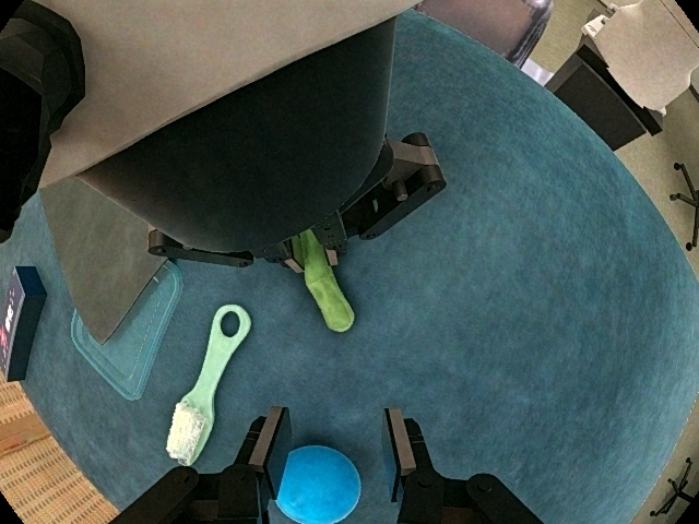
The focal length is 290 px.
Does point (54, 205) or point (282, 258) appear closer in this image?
point (282, 258)

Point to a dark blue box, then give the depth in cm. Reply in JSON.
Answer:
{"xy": [24, 286], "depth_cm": 17.1}

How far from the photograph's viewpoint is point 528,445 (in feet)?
0.62

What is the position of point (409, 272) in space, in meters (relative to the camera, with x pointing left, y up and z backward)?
(-0.043, -0.007, -0.204)

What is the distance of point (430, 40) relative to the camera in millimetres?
226

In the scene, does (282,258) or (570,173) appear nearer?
(282,258)

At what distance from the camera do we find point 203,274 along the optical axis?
8.02 inches

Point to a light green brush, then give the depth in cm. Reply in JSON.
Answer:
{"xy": [186, 448], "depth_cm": 17.2}

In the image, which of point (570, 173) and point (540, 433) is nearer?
point (540, 433)

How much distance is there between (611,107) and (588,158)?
0.18 meters

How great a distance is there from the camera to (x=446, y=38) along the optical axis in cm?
22.7

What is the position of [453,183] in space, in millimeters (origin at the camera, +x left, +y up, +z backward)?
(-82, 61, -210)

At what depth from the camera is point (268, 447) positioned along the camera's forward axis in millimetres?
85

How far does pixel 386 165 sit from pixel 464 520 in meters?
0.12

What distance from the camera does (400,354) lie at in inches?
7.81

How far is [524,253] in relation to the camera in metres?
0.20

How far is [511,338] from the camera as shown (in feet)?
0.65

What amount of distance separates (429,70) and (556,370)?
11.69 inches

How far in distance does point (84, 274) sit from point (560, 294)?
43.2 cm
